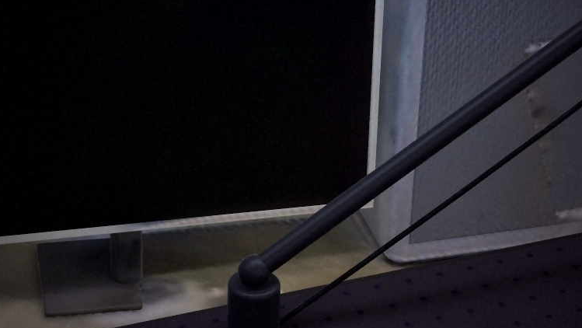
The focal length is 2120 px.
Query: Let me know whether the surface at [144, 197] is farther from the camera than 4 m. Reply YES or NO.
Result: NO.
Query: Let me know whether the surface at [554, 130] is farther from the camera than 1 m. Reply YES or NO.
Result: YES.
Query: Let me know whether the surface at [84, 184] is farther from the camera than 5 m. Reply YES or NO.
Result: NO.
Query: Let me know whether the surface at [34, 146] is farther from the camera than 5 m. Reply YES or NO.
Result: NO.
